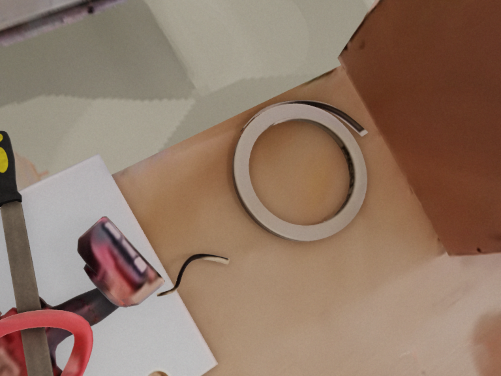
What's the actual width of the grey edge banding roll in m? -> Approximately 0.237 metres.
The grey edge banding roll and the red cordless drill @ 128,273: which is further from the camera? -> The grey edge banding roll.
